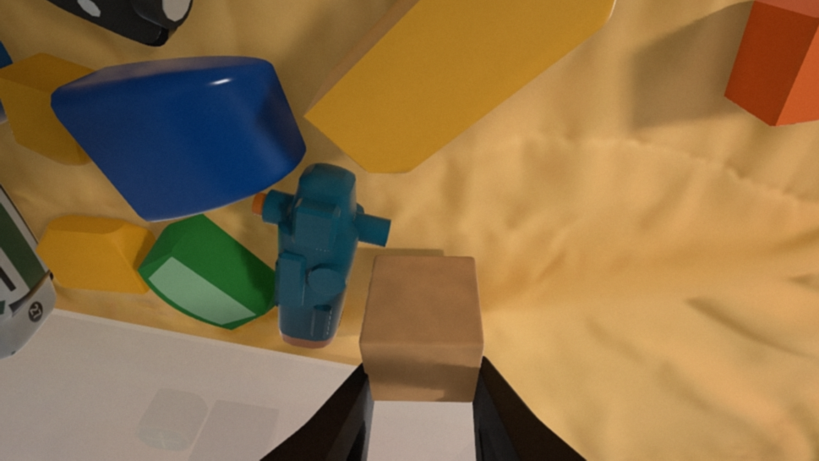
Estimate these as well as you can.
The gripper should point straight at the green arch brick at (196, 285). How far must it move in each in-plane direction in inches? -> left by 2.6 inches / up by 1.0 inches
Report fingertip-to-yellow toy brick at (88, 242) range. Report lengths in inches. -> 4.0 inches
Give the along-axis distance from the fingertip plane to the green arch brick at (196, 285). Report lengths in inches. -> 0.3 inches
